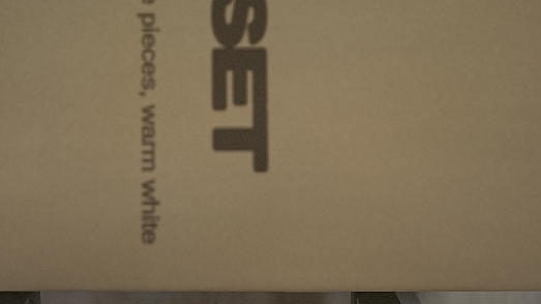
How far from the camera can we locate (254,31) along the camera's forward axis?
179 millimetres

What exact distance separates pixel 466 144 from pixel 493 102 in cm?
1.1

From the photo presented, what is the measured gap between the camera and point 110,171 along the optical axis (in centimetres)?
17.6

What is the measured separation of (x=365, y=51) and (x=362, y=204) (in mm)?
34

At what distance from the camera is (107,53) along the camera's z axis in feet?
0.585

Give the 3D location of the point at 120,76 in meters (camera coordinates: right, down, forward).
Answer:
(-0.033, -0.017, 0.178)

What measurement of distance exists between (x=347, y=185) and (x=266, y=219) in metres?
0.019

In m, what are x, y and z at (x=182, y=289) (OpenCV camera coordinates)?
(-0.019, 0.030, 0.174)

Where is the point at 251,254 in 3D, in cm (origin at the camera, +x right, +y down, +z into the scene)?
(-0.4, 2.2, 17.5)

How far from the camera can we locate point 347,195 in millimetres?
176

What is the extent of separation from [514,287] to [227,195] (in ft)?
0.214

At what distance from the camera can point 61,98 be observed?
0.177 m

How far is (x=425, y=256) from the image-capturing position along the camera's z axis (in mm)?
176

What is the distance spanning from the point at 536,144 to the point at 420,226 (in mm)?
31

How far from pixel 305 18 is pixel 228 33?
18 millimetres

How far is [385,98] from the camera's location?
0.585 feet

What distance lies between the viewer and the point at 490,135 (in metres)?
0.178

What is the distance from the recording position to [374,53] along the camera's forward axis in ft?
0.588
